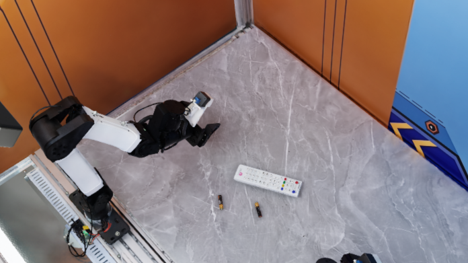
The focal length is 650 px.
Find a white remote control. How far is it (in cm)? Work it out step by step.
Position in the image: (276, 179)
Endpoints: (236, 171), (299, 189)
Apparent span = sqrt((299 - 236)^2 + (189 - 171)^2) = 66 px
Real span: about 18.3 cm
Depth = focal length * real span / apparent span = 650 * 18.3 / 66 = 180.2 cm
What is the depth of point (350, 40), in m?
1.795
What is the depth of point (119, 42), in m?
1.845
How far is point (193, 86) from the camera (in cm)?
200.1
